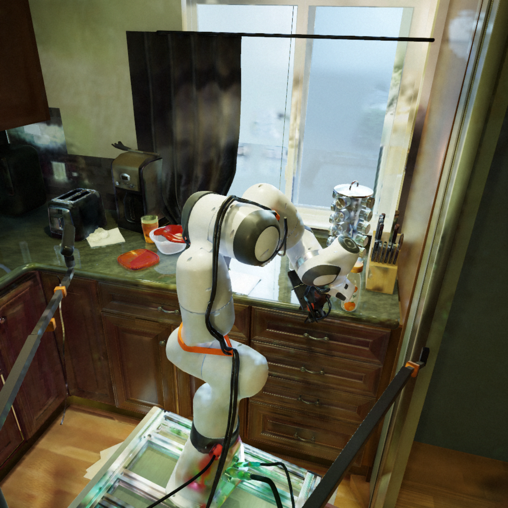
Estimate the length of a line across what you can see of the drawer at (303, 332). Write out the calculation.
Physical size ≈ 51.6 cm
Edges: (251, 324), (387, 347)
Apparent size = √((387 - 251)² + (347 - 324)²) = 138 px
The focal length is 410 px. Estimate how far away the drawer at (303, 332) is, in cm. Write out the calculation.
Distance from the camera = focal length × physical size / apparent size = 410 × 51.6 / 138 = 153.3 cm
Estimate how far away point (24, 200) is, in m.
2.165
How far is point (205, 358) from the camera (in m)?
0.897
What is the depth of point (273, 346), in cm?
164.1
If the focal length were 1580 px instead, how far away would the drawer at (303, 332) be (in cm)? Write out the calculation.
Distance from the camera = focal length × physical size / apparent size = 1580 × 51.6 / 138 = 590.8 cm
